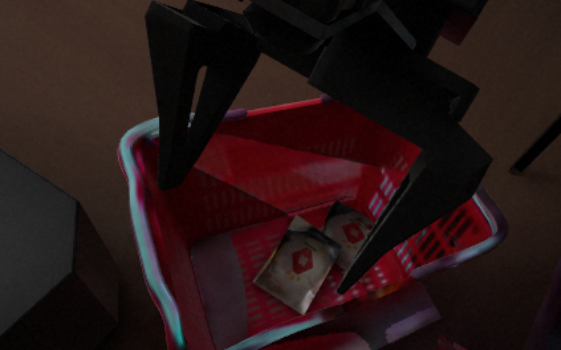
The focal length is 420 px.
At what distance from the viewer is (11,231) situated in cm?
51.4

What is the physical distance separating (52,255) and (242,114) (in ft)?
0.81

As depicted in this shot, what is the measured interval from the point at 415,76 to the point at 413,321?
531mm

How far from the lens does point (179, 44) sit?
162mm

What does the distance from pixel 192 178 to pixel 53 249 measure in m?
0.16

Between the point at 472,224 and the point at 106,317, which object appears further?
the point at 106,317

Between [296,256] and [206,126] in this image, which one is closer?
[206,126]

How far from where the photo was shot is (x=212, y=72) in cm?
21.3

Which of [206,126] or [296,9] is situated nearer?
[296,9]

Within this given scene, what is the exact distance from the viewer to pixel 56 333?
537 mm

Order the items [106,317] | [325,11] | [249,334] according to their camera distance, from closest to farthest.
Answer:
[325,11], [249,334], [106,317]

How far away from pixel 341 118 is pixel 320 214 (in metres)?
0.18

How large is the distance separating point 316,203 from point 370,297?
0.30 meters

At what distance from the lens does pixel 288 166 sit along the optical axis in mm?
584

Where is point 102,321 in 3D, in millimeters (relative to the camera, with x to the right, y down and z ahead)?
(-228, 197, 622)

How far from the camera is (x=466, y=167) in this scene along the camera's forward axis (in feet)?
0.44

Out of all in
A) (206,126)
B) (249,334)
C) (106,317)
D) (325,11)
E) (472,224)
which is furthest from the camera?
(106,317)

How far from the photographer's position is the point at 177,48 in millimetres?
164

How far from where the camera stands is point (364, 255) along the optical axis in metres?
0.17

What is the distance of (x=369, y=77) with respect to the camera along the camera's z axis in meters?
0.14

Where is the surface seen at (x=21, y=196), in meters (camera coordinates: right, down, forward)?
(-0.279, 0.025, 0.538)

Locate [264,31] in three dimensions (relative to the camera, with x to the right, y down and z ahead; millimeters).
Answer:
(-2, -30, 92)

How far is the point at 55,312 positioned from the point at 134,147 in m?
0.20
